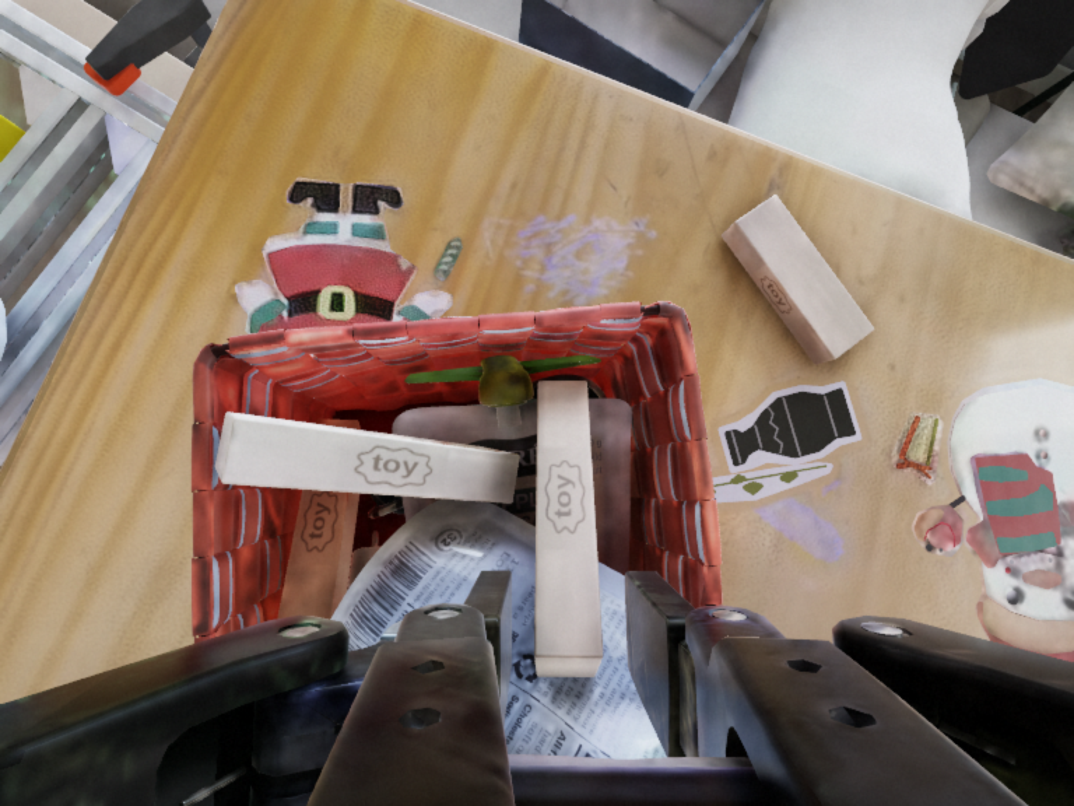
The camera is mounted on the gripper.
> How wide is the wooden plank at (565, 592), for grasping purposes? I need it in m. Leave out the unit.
0.014
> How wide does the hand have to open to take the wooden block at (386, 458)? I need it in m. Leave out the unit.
0.015
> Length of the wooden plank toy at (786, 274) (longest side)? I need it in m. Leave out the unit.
0.075
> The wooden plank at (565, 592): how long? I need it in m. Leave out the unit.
0.076
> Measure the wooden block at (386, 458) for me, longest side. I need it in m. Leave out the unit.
0.075
